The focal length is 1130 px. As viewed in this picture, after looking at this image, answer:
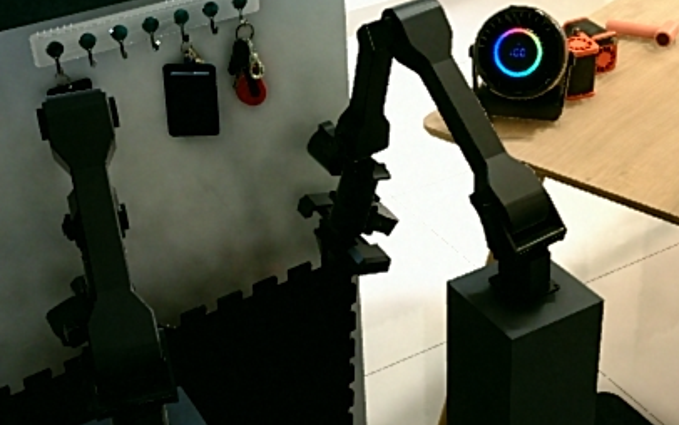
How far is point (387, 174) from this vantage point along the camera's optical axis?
5.335ft

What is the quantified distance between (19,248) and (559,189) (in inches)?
73.36

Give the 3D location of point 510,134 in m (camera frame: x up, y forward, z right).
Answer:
(0.127, 1.846, 0.280)

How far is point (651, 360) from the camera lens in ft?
8.212

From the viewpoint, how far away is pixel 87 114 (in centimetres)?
121.2

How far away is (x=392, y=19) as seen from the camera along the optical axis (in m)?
1.383

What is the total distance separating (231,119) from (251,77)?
0.075m

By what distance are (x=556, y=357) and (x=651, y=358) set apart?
1212 mm

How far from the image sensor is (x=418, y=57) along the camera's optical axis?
1.378 metres

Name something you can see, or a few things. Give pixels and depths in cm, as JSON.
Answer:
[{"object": "round black fan", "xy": [515, 54], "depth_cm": 182.0}, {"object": "dark card holder", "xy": [193, 89], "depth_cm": 158.4}, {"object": "keys", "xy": [255, 87], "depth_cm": 163.7}]

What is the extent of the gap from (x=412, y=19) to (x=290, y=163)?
441mm

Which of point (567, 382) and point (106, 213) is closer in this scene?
point (106, 213)

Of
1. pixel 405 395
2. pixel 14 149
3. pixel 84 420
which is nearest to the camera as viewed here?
pixel 14 149

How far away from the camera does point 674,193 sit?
1669 mm

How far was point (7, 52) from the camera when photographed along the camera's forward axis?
57.21 inches

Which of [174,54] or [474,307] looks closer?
[474,307]

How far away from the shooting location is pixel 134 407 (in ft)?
3.788

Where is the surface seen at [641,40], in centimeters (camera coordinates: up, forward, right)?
(32.4, 212.4, 57.1)
